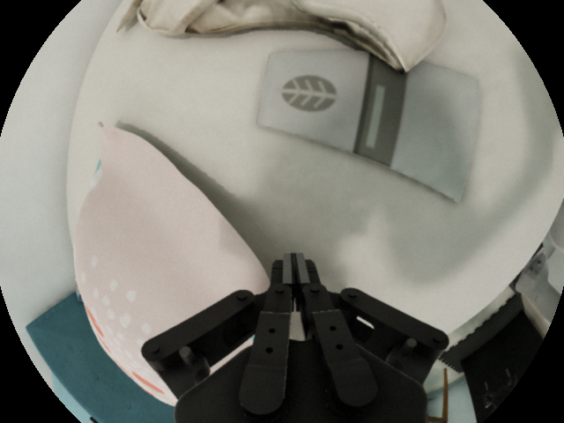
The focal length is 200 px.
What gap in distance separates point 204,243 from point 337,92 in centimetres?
17.2

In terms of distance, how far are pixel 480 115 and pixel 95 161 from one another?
23.63 inches

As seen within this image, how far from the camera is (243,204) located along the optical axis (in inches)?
7.96

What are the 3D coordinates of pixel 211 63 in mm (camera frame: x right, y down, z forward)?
(-75, -159, 166)

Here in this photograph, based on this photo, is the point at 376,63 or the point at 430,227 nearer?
the point at 376,63

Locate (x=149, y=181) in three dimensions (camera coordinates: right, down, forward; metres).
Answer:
(-0.148, -0.034, 0.188)

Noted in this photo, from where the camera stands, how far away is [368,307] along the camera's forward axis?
0.257 ft

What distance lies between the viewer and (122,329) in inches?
5.70

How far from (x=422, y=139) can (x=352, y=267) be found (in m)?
0.138

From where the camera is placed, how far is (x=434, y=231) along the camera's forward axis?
15.5 cm

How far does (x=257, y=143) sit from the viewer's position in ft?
0.590

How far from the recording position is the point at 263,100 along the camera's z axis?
0.161 meters

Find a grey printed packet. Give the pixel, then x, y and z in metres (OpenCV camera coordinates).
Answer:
(351,106), at (0.056, -0.086, 0.142)

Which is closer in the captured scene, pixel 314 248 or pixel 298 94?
pixel 298 94

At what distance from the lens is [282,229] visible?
19.8 cm

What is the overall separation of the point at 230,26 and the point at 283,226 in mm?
210

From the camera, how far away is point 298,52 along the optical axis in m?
0.139
